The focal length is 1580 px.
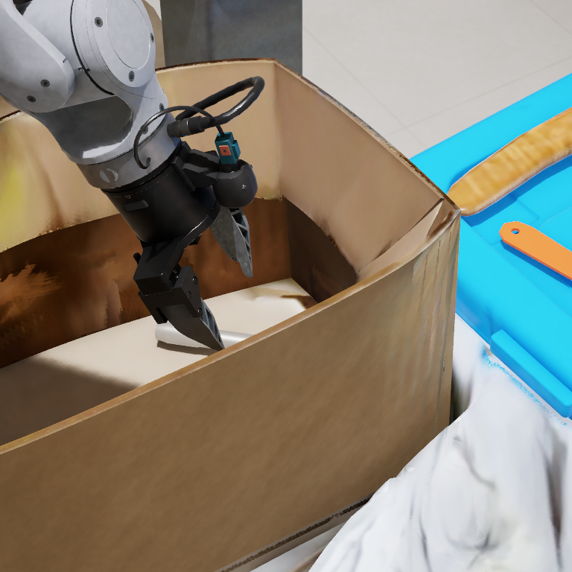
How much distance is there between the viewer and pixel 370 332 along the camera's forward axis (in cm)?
119.4

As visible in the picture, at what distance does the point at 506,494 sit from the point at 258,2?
55.5 cm

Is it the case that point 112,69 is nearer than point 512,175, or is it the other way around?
point 112,69

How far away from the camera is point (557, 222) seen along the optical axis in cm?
141.1

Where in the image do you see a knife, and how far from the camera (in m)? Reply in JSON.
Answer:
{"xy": [506, 177], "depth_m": 1.430}

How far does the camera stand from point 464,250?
1379 mm

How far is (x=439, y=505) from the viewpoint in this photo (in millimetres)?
1320

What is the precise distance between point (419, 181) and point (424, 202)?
0.057ft

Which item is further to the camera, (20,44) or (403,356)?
(403,356)

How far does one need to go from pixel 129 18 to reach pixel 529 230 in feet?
1.591

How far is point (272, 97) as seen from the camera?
4.557 feet

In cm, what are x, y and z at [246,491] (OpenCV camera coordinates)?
(-3.1, 16.2, 124.0)

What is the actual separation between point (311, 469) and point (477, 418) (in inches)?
6.06

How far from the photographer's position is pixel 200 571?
128.5 centimetres

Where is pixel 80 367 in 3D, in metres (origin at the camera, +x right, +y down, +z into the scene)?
(-0.191, 0.076, 1.470)

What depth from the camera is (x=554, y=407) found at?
129.1 centimetres

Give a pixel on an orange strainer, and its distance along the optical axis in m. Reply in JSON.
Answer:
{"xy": [544, 252], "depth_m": 1.376}

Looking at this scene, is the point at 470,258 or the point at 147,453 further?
the point at 470,258

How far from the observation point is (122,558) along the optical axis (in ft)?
3.963
